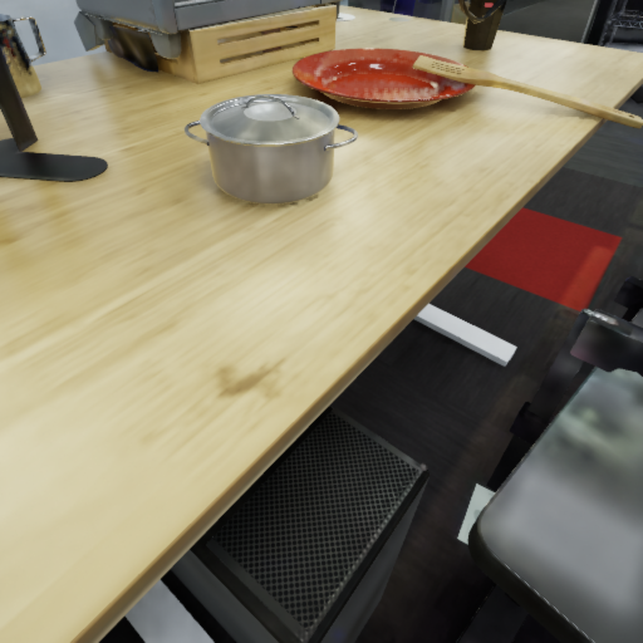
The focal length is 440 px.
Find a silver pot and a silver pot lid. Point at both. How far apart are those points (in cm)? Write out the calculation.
Silver pot: pixel (256, 177), depth ≈ 36.3 cm
Silver pot lid: pixel (264, 117), depth ≈ 39.2 cm
Difference in the image plane ≈ 6.4 cm
Depth difference = 39.2 - 36.3 = 2.9 cm
Total distance = sqrt(difference in the image plane^2 + depth difference^2) = sqrt(6.4^2 + 2.9^2) = 7.0 cm
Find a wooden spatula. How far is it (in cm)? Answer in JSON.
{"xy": [448, 70], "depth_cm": 58.3}
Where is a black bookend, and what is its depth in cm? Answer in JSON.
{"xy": [11, 163], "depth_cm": 43.1}
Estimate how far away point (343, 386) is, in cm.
26.0
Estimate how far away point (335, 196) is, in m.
0.401
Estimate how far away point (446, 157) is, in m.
0.466
